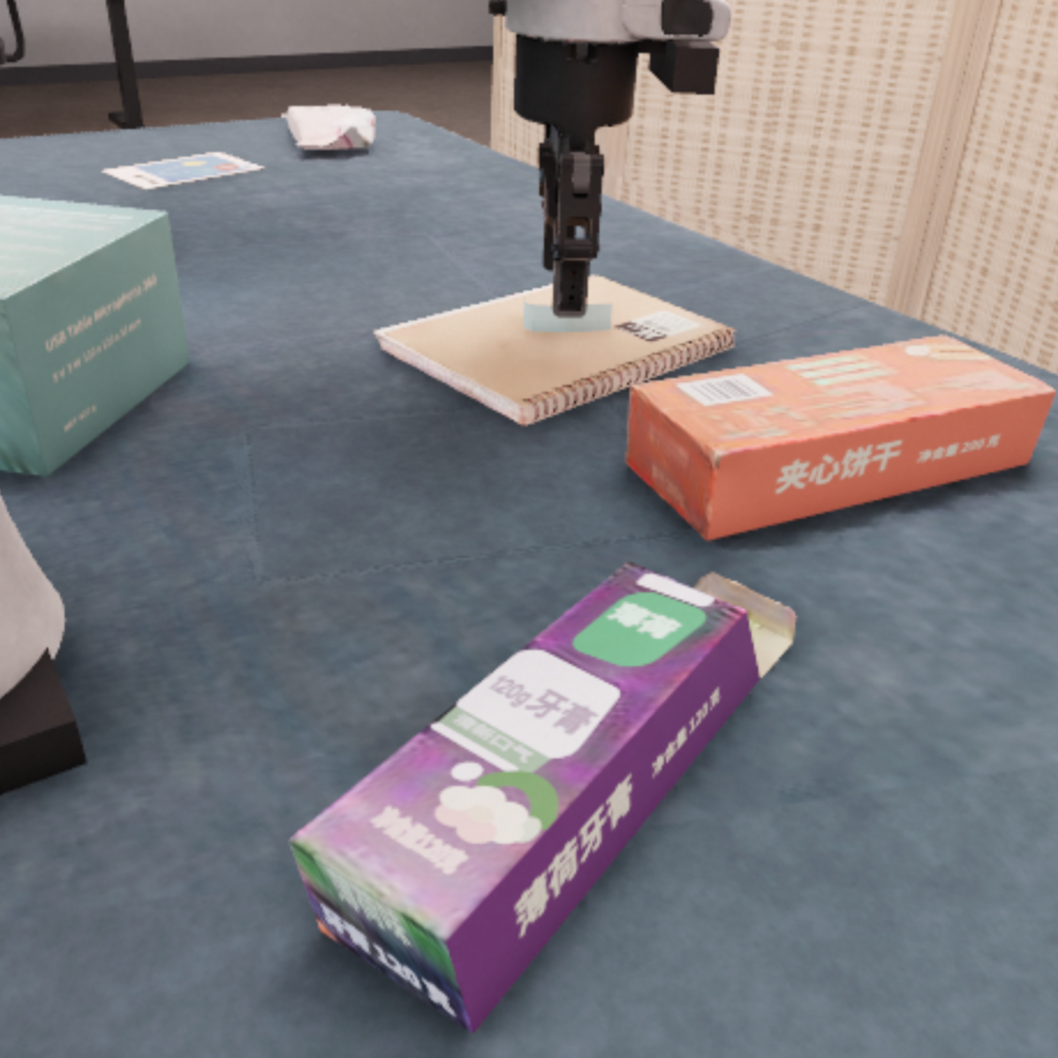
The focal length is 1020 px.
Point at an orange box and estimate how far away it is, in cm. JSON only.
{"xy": [847, 404], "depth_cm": 55.0}
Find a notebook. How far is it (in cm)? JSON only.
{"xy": [646, 339], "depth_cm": 71.7}
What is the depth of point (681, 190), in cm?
159.8
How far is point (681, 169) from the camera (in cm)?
158.2
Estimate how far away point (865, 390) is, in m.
0.57
